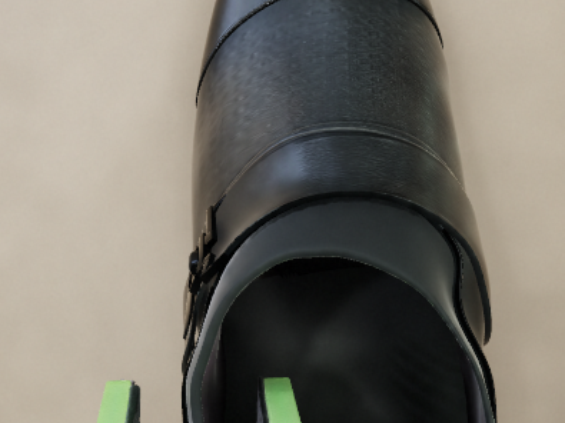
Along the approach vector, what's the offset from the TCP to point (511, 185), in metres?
0.063
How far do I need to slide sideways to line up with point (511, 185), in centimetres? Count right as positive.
11.0
